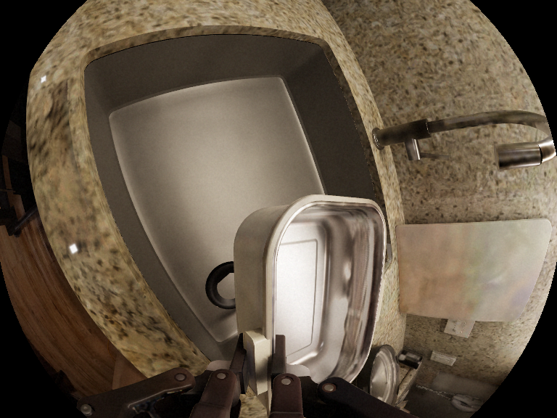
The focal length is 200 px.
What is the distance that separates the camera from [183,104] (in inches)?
12.47

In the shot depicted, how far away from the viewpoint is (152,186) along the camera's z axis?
29.6cm

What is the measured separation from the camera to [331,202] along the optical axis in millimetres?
107

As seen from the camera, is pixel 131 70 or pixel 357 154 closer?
pixel 131 70

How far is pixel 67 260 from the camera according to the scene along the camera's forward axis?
103mm

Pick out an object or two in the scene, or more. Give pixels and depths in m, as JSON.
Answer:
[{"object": "cutting board", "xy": [431, 255], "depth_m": 0.354}, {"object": "black cylindrical container", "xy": [415, 358], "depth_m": 0.498}]

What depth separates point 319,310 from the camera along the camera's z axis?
184mm

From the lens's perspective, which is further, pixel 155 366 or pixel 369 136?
pixel 369 136

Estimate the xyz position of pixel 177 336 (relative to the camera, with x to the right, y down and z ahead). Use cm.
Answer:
(-11.1, 14.0, 16.2)

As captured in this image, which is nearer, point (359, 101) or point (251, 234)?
point (251, 234)

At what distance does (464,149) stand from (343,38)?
0.371 m

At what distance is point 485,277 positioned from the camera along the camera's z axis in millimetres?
249

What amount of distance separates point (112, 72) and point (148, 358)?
368 mm

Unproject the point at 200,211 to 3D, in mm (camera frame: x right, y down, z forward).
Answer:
(-146, 5, 346)

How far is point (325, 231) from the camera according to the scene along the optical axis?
187 millimetres

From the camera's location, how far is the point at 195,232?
1.116 ft

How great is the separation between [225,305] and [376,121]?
1.686 ft

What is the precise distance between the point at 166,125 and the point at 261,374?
0.389 meters
